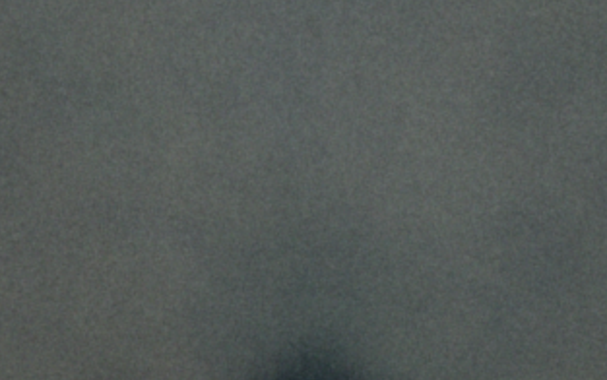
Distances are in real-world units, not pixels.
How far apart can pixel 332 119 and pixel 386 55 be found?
0.037 feet

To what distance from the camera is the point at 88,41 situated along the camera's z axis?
131 mm

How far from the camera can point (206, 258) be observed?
14.5cm

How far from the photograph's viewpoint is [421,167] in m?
0.14

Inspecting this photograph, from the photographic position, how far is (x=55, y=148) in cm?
13.7

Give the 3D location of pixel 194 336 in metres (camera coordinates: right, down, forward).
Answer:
(-0.016, 0.022, 0.150)

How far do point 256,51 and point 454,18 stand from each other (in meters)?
0.03

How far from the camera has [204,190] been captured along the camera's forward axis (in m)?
0.14

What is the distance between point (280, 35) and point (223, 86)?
10 millimetres

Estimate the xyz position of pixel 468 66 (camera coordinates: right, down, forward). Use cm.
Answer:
(2.2, -1.7, 13.5)

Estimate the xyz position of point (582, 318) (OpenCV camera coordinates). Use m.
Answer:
(0.042, 0.019, 0.152)

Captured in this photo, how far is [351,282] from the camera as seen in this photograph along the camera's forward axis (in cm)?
14.7

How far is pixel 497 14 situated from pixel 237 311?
0.185 feet

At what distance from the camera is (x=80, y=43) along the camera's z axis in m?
0.13

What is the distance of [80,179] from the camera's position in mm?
139

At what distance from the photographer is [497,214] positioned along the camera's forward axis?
0.14 metres
